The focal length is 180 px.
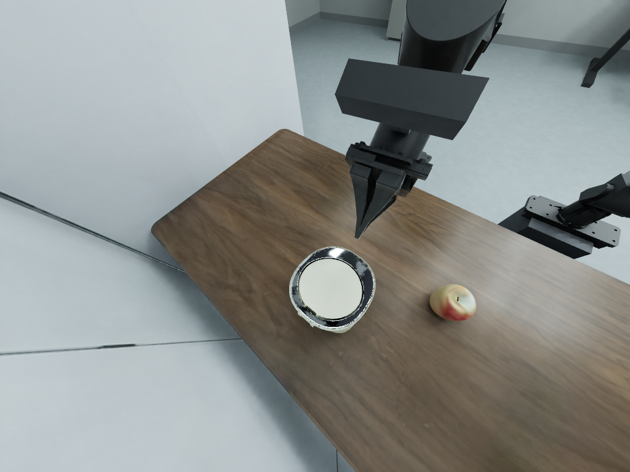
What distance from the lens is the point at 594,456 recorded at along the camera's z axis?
0.28 metres

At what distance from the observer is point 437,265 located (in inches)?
17.01

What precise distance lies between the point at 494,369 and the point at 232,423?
0.47 meters

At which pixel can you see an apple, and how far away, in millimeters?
[447, 300], 338 millimeters

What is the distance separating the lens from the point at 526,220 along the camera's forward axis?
0.56 metres

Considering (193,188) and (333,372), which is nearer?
(333,372)

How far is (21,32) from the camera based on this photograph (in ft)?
0.92

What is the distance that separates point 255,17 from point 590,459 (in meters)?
1.10

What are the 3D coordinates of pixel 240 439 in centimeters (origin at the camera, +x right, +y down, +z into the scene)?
(-11.6, 32.0, 28.9)

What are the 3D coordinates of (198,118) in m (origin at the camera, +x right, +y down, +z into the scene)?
(-0.324, -0.326, 0.513)

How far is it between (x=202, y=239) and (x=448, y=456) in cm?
66.5

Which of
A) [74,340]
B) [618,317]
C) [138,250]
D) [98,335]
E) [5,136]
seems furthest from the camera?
[138,250]

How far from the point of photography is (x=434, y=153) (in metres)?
1.64

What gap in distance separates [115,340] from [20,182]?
1.254 ft

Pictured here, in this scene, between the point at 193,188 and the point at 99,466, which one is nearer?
the point at 99,466

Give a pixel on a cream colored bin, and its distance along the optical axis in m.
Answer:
[342, 275], 0.306 m

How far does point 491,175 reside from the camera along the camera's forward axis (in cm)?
147.5

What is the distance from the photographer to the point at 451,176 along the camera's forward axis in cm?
150.6

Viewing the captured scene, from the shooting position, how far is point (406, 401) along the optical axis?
0.33 meters
